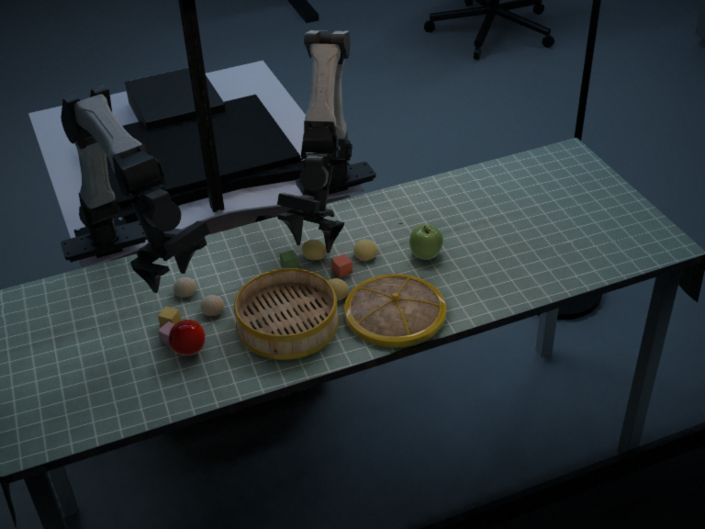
**Question:** Say which is nearer to the lens: the red apple @ 184,340 or the spot at pixel 443,354.
**Answer:** The red apple @ 184,340

**Question:** Say which is nearer to the lens: the bamboo steamer basket @ 315,289 or the spot at pixel 188,435.
**Answer:** The bamboo steamer basket @ 315,289

**Question:** Say which is nearer to the lens: the spot at pixel 470,280 or the spot at pixel 182,140.
**Answer:** The spot at pixel 470,280

**Question:** Say which is nearer to the lens: the spot at pixel 392,233 or the spot at pixel 245,461.
**Answer:** The spot at pixel 392,233

**Question:** How far is the woven bamboo steamer lid @ 392,308 from where the picture was taken?
**Answer:** Around 205 centimeters

**Question:** is the green apple @ 426,241 closer than 500 centimeters to the camera
Return a boolean.
**Answer:** True

